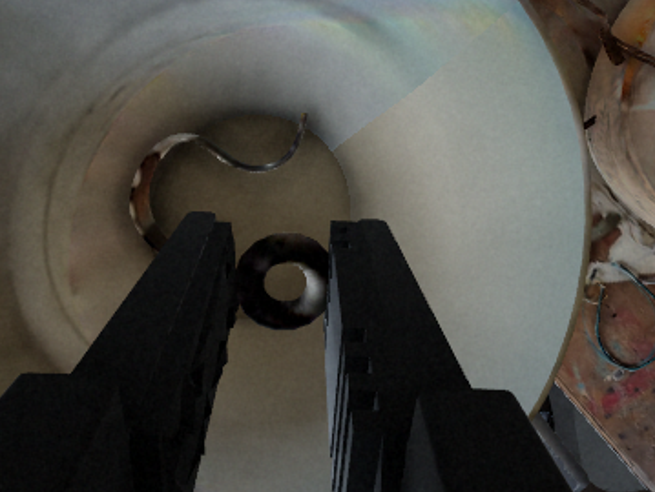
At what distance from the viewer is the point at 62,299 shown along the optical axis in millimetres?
142

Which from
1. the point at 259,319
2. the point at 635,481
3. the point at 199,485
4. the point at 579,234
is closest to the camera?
the point at 259,319

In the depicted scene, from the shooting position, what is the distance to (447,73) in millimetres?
116

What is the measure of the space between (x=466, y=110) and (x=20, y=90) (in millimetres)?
99

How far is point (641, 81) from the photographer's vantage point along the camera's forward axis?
1.102 feet

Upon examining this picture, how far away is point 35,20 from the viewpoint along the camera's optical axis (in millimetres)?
107

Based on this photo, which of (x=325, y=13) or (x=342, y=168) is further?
(x=342, y=168)

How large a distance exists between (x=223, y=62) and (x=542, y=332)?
0.107 m

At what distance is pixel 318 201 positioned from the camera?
183 mm

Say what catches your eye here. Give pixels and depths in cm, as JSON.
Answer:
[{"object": "thin wavy strip", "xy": [154, 159], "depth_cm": 16.6}, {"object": "black washer", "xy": [289, 250], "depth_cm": 6.5}]

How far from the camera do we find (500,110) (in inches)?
4.46

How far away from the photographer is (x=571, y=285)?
11.1 centimetres

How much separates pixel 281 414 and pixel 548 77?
105 millimetres

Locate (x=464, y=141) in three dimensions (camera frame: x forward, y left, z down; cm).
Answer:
(12.1, -3.1, -2.4)

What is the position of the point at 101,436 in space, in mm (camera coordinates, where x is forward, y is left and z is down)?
(28, 13, 11)

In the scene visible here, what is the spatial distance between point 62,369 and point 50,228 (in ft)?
0.125

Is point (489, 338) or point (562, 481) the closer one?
point (562, 481)

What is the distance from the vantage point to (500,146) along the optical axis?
0.116 metres
